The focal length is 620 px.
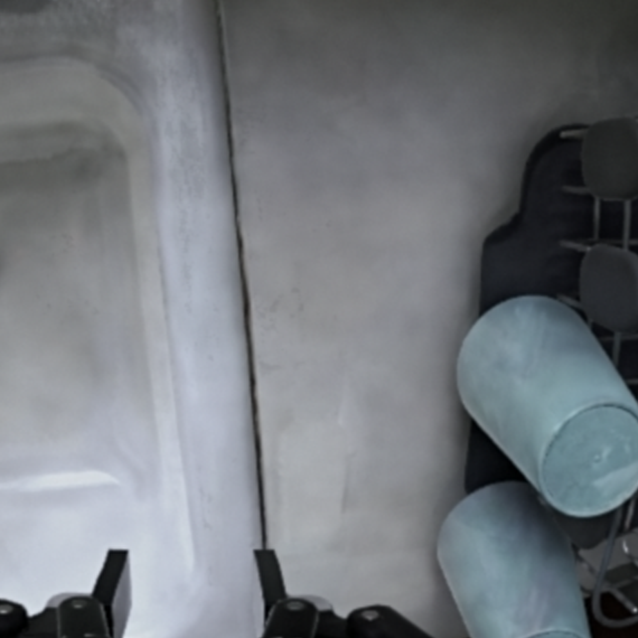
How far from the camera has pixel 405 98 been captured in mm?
351

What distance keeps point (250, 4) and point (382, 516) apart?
33.3 centimetres

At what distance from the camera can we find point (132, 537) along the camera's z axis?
0.48 m

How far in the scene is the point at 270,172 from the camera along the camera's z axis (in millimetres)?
340

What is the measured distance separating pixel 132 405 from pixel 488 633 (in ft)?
1.17

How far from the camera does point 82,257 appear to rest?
0.50m

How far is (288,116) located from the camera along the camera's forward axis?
0.34 m

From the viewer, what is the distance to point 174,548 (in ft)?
1.41

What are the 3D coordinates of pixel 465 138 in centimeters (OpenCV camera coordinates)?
(9.2, -10.9, 36.7)

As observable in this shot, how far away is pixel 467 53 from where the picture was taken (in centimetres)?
35.5

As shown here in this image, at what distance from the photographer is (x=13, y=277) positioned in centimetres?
48.6

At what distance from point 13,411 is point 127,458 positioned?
0.11 metres

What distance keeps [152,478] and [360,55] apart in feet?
1.27

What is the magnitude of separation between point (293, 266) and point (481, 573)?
206 mm

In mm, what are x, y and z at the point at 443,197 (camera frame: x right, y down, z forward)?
(77, -73, 371)

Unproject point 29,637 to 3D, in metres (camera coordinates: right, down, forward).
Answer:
(-0.068, 0.080, 0.127)

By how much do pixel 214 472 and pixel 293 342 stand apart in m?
0.09

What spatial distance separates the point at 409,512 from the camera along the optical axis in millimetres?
416
